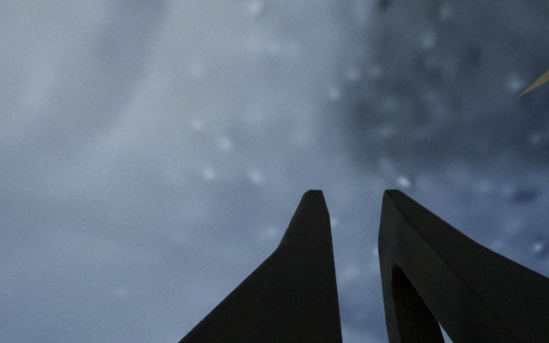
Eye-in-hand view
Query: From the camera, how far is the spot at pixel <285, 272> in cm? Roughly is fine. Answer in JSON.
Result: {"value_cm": 8}
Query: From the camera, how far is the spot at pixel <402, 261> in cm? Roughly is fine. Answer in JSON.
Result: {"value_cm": 10}
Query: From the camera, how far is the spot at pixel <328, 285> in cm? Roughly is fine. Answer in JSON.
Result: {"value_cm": 7}
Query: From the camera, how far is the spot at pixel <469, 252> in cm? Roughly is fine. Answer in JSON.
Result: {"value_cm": 9}
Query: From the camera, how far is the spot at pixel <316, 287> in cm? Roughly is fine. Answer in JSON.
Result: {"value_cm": 7}
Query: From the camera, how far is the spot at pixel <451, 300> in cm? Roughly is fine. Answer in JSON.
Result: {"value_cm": 8}
